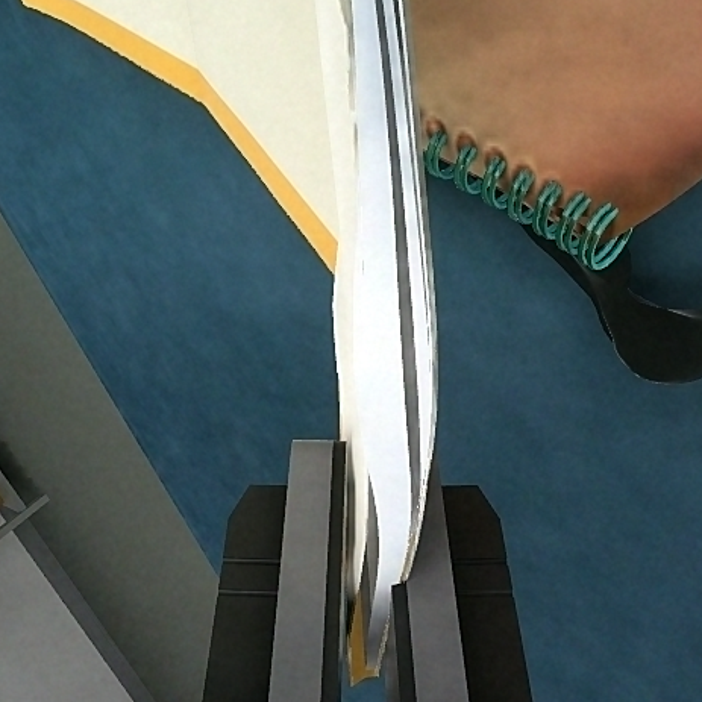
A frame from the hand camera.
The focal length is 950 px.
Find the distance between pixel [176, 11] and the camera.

Roughly 19 cm from the viewpoint.

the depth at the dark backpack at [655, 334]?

16 cm.

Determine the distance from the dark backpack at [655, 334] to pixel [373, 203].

11 cm or so.

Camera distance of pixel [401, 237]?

Pixel [401, 237] sits about 7 cm away.

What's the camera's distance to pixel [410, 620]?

Roughly 10 cm.

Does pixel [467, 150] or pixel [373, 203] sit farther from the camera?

Farther: pixel [467, 150]

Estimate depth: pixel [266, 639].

Somewhere near 10 cm.

